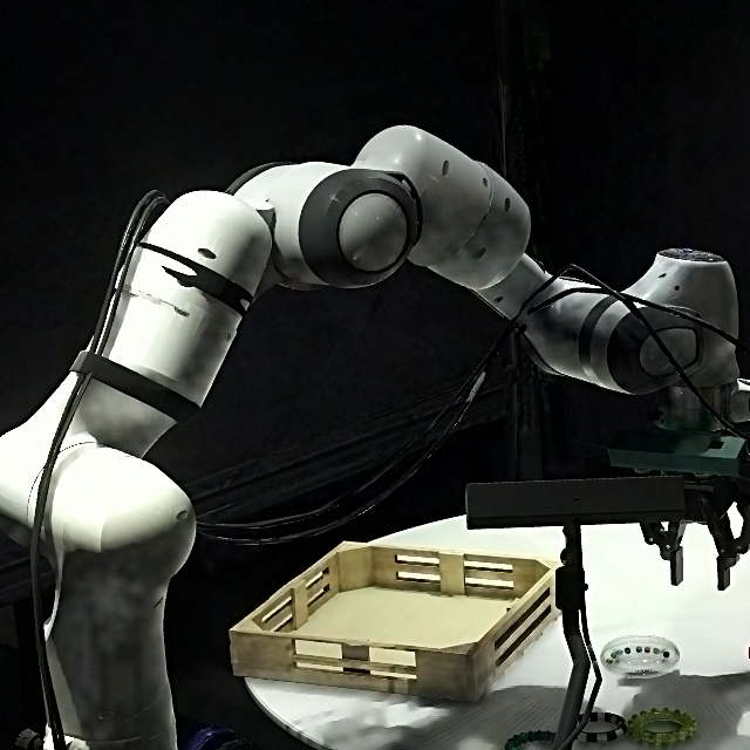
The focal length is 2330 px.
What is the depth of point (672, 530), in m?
2.421
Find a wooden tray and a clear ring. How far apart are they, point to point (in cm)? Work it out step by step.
Wooden tray: at (322, 639), depth ≈ 246.5 cm
Clear ring: at (625, 667), depth ≈ 243.9 cm
Offset across the image ≈ 31.8 cm
Depth offset = 246.5 - 243.9 = 2.6 cm
Total distance = sqrt(offset across the image^2 + depth offset^2) = sqrt(31.8^2 + 2.6^2) = 31.9 cm
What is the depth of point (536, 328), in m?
2.357
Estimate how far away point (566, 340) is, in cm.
232.8
